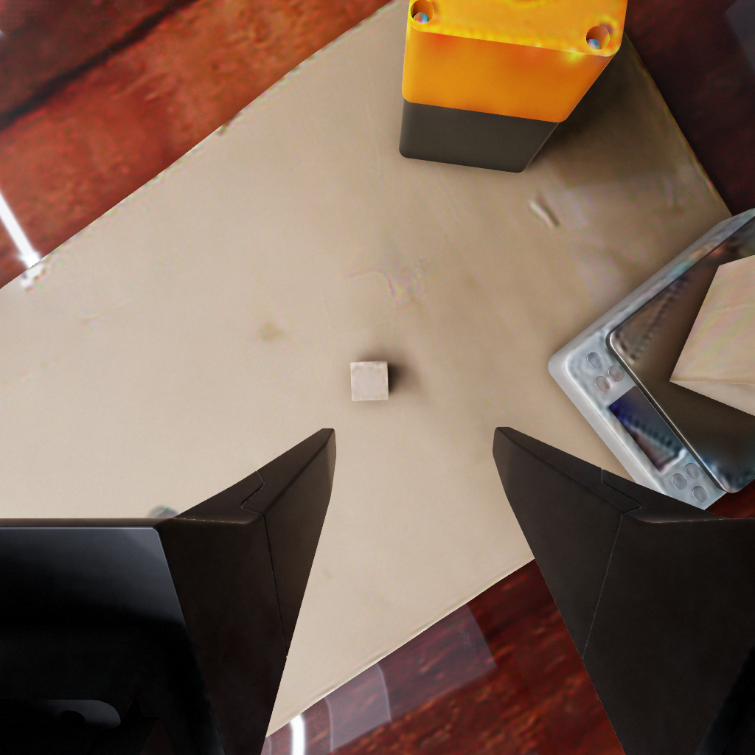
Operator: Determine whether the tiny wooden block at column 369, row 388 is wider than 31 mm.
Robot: no
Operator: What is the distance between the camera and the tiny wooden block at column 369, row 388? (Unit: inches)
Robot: 6.3 in
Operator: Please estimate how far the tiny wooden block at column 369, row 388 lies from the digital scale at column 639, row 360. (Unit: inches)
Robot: 5.1 in
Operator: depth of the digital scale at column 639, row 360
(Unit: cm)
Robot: 15.9 cm
